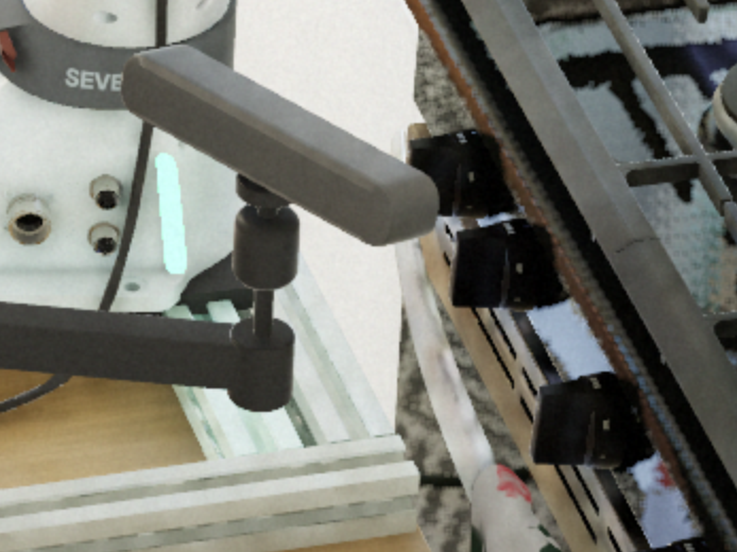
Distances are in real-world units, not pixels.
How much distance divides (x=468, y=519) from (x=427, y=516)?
91 millimetres

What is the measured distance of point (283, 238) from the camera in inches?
112.13

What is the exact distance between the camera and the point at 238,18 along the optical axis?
14.563 ft

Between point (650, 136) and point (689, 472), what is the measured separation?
0.364 m

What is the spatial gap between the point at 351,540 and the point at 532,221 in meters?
0.274

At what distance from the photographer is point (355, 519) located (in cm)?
329.8

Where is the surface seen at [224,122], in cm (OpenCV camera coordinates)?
(-6.4, -6.9, 283.6)

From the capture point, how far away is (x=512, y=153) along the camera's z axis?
3525 mm

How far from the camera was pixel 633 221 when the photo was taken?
340.1cm

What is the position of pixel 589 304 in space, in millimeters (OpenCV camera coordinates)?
(119, 15, 3414)

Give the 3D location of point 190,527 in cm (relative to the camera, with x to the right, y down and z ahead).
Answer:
(-9.2, 13.0, 328.2)

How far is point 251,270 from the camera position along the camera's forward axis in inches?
112.47

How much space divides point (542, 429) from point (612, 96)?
11.28 inches

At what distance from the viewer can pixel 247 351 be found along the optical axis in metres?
2.881

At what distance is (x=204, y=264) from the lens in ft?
11.247

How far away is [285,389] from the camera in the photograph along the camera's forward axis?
2.898 m
